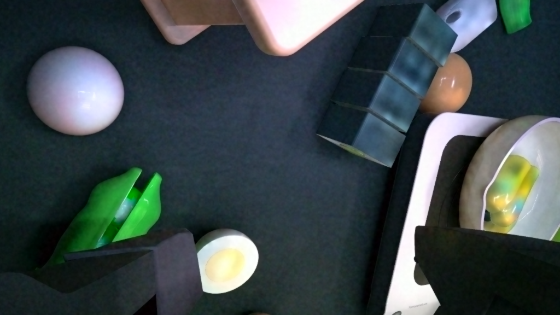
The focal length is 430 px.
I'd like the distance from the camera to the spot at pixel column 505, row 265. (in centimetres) 7.4cm.
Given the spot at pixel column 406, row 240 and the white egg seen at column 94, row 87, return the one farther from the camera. The spot at pixel column 406, row 240.
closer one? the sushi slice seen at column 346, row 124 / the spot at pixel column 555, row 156 The sushi slice seen at column 346, row 124.
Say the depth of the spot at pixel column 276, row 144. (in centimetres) 26.0cm.
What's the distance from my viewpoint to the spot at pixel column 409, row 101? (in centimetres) 25.7cm.
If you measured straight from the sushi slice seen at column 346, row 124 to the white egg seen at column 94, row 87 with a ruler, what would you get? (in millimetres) 139mm.
